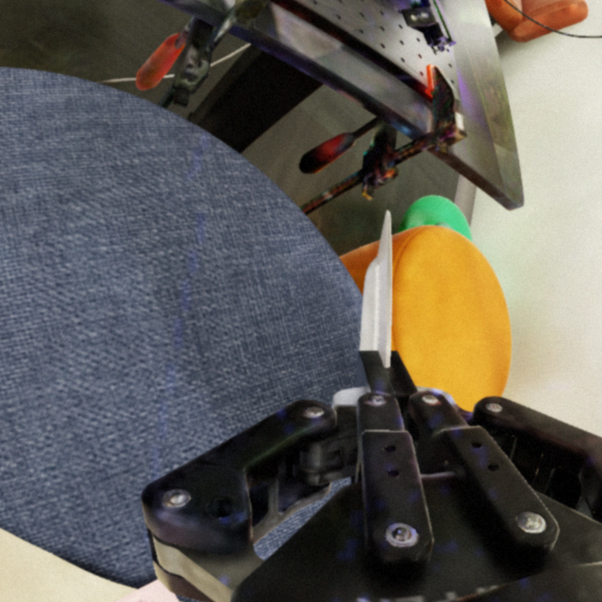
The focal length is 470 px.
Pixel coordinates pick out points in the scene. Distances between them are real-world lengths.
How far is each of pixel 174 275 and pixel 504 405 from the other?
8.13 inches

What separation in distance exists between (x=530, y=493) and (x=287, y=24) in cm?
36.1

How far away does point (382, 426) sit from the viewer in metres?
0.114

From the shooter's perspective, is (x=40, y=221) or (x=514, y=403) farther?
(x=40, y=221)

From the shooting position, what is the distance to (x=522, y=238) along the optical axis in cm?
139.1

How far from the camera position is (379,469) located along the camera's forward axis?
9.1 centimetres

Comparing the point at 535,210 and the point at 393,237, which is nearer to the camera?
the point at 393,237

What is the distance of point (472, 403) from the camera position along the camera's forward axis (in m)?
0.891

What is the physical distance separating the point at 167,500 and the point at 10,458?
0.170 meters

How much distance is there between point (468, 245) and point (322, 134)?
65.4 centimetres

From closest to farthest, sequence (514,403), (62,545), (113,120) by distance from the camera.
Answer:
1. (514,403)
2. (62,545)
3. (113,120)

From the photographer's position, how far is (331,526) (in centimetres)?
8.3

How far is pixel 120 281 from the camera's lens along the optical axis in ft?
0.825

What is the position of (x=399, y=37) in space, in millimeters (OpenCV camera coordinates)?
(98, -255, 395)

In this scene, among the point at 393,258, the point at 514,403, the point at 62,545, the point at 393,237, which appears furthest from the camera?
the point at 393,237

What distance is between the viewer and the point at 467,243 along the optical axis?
982mm

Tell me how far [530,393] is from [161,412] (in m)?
1.073

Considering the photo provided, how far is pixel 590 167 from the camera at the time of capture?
128.7 cm

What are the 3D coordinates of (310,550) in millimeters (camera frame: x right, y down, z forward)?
(2, 45, 77)

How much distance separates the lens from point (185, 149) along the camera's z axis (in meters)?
0.293

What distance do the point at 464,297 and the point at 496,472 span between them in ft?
2.920

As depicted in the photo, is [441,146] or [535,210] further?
[535,210]

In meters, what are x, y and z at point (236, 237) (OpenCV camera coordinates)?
(-0.042, -0.042, 0.304)
